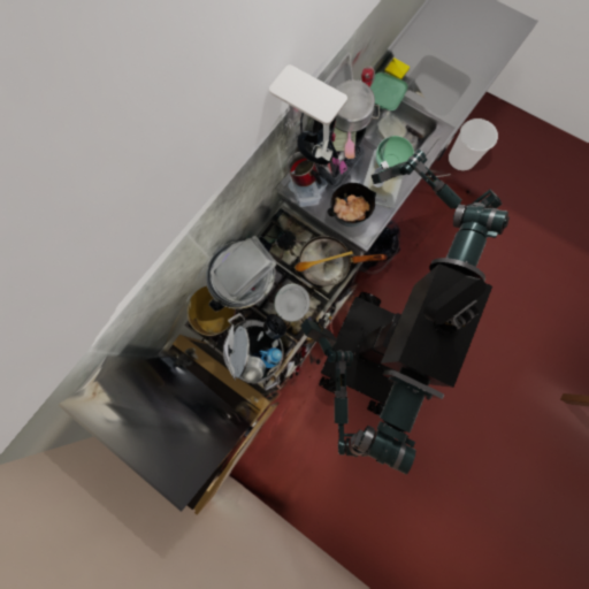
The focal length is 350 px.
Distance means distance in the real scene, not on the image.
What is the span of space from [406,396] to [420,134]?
1.612 meters

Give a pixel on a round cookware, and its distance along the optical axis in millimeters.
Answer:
(220, 299), 1619 millimeters

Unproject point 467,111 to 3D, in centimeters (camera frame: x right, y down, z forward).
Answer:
(93.3, -98.9, 190.4)

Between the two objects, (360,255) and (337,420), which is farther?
(360,255)

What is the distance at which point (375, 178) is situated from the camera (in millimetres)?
1599

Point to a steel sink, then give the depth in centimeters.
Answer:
(425, 111), 191.7 centimeters

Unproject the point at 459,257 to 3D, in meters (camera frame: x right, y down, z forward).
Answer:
(0.507, -0.115, 1.085)

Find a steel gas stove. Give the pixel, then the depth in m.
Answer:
(349, 287), 2.348 m

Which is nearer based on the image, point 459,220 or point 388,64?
point 459,220

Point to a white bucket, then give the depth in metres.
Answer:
[474, 131], 2.619 metres

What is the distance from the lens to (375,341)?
5.652 ft

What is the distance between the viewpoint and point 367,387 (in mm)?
2197

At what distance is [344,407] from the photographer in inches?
53.15

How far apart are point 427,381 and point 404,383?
7.5 cm

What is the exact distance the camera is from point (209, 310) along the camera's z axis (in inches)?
70.91

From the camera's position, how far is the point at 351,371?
2223mm

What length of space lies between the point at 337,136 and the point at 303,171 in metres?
0.226

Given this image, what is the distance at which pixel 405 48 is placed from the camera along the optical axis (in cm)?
200.7

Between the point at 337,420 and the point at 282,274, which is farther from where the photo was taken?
the point at 282,274

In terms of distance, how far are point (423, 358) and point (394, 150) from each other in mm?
1282

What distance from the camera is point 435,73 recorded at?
6.761 feet
